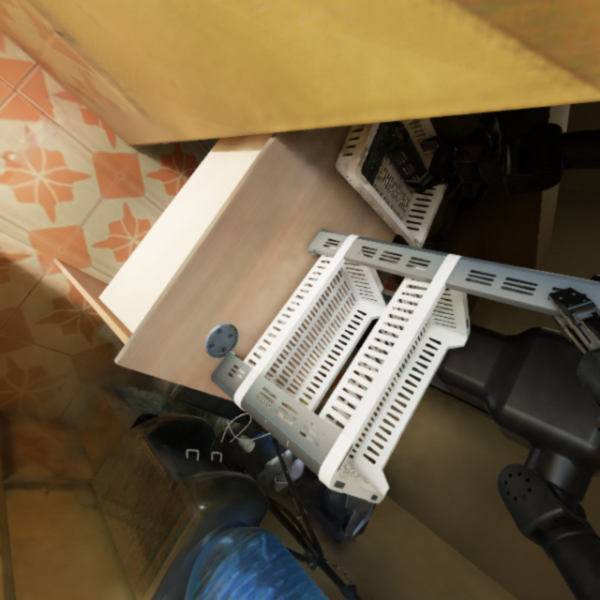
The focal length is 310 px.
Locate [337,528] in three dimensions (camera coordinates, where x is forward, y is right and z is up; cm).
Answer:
(146.5, 17.3, -106.6)

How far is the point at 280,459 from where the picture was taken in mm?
1264

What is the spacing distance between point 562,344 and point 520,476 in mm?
292

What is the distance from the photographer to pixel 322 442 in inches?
17.45

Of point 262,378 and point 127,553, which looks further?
point 127,553

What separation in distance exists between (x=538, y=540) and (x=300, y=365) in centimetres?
55.1

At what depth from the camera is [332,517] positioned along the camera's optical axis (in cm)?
149.2

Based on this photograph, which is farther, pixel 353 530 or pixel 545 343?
pixel 353 530

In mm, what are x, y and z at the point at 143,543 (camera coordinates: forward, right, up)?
(734, -365, -569)

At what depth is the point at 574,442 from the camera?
0.596 meters

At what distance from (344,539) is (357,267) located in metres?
1.392

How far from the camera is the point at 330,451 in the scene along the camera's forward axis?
0.430 metres

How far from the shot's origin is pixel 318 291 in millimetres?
608

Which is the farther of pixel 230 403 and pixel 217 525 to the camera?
pixel 230 403

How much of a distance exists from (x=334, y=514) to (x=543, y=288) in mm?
1496

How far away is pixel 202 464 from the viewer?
0.977m

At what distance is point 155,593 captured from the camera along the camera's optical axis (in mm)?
677
